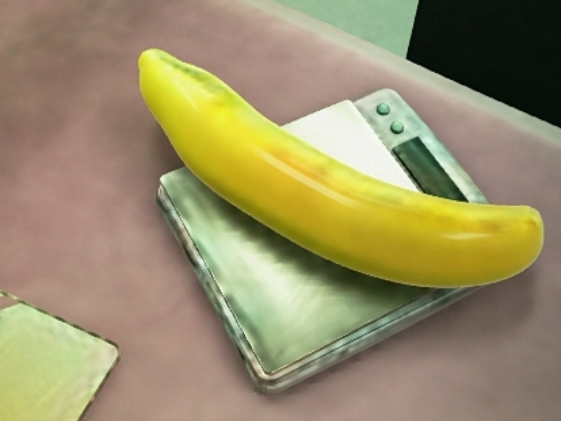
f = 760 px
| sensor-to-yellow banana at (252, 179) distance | 28.7 cm |
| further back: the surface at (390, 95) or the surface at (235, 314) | the surface at (390, 95) |
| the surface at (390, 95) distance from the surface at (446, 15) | 19.6 cm |
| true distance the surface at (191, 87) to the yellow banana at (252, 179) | 4.9 cm |
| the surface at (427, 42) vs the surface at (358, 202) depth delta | 27.9 cm |
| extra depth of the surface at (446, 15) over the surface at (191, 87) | 22.0 cm |
